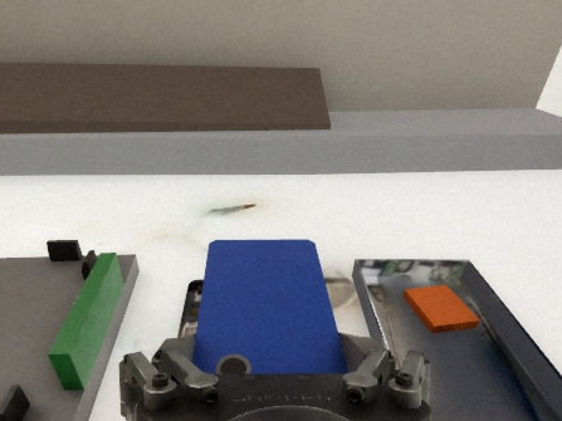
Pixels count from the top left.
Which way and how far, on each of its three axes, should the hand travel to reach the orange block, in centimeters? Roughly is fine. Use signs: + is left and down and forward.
[-15, -1, 7]

